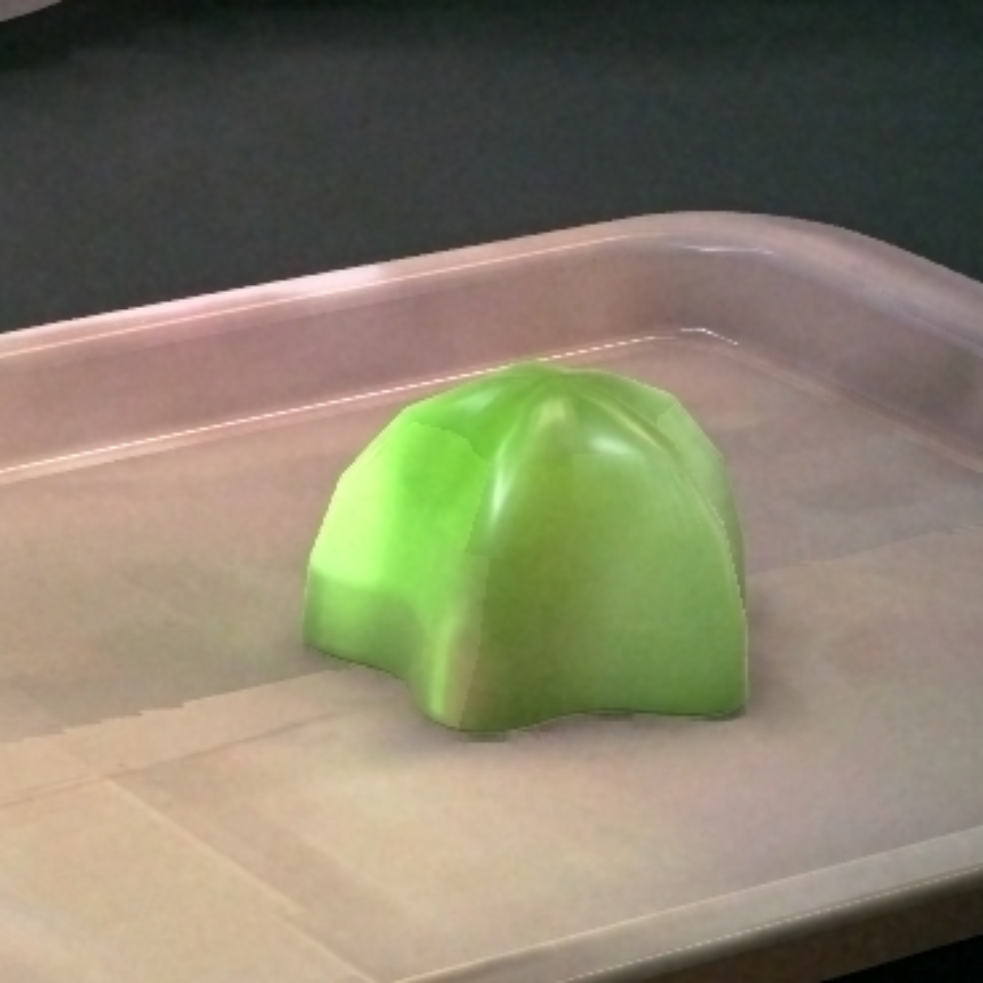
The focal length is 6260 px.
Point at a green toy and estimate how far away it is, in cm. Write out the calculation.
Location: (572, 588)
Opposite edges: (309, 555), (745, 538)
Apparent size = sqrt((745 - 309)**2 + (555 - 538)**2) = 436 px
True size ~ 3.9 cm
Depth = focal length * true size / apparent size = 6260 * 3.9 / 436 = 56.0 cm
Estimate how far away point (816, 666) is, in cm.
55.8
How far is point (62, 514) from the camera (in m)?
0.590
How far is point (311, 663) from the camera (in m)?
0.557
